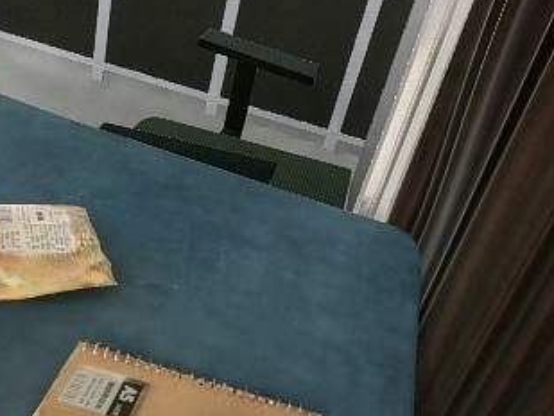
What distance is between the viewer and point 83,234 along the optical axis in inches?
23.50

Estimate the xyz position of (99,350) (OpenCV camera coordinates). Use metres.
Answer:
(-0.145, 0.116, 0.520)

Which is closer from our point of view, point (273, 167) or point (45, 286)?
point (45, 286)

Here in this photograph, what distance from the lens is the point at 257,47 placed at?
5.104 feet

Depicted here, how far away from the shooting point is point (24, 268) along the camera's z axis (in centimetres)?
54.9

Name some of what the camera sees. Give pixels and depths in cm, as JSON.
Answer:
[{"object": "beige snack bag", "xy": [29, 248], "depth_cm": 55.2}]

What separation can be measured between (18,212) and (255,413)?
0.925 feet

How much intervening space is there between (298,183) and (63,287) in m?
0.926

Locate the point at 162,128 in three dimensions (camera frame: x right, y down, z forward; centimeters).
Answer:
(-27.6, -19.2, 151.8)

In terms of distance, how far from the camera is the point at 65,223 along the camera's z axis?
0.597 metres

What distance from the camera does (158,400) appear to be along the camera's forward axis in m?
0.493

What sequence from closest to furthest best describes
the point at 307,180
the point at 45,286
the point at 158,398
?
the point at 158,398 → the point at 45,286 → the point at 307,180

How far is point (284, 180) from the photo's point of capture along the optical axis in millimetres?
1449

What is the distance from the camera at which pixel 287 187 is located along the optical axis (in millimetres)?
1426

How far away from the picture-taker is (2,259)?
1.778 feet

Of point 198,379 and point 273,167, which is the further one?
point 273,167

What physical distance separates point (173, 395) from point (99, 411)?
58mm

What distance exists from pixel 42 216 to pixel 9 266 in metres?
0.068
